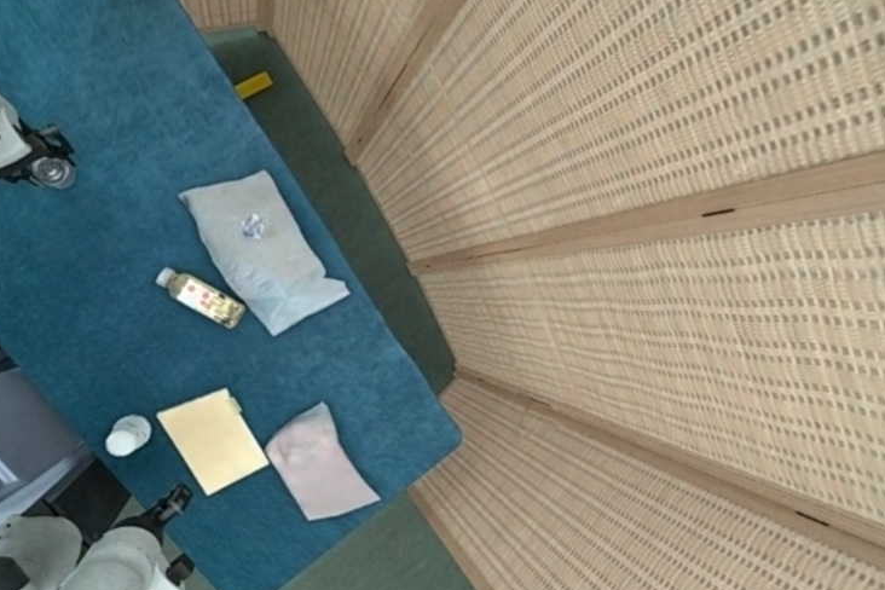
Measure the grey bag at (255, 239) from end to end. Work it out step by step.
Actual size ≈ 35.3 cm
Edges: (216, 183), (308, 314)
Size in pixels = √((308 - 216)² + (314 - 183)²) = 160 px
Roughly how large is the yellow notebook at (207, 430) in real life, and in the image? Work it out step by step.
Actual size ≈ 21.6 cm
Edges: (192, 400), (234, 481)
Size in pixels = √((234 - 192)² + (481 - 400)²) = 91 px
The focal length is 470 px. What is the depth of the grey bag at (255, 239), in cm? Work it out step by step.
Depth = focal length × actual size / size in pixels = 470 × 35.3 / 160 = 103.7 cm
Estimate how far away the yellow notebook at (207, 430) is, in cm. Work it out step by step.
Depth = focal length × actual size / size in pixels = 470 × 21.6 / 91 = 111.6 cm
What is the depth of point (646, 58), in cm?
60.4
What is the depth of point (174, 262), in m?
1.047
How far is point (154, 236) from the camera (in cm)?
103.1
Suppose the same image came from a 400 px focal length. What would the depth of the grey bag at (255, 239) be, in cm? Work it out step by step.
Depth = focal length × actual size / size in pixels = 400 × 35.3 / 160 = 88.2 cm
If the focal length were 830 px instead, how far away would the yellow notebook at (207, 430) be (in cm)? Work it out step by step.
Depth = focal length × actual size / size in pixels = 830 × 21.6 / 91 = 197.0 cm
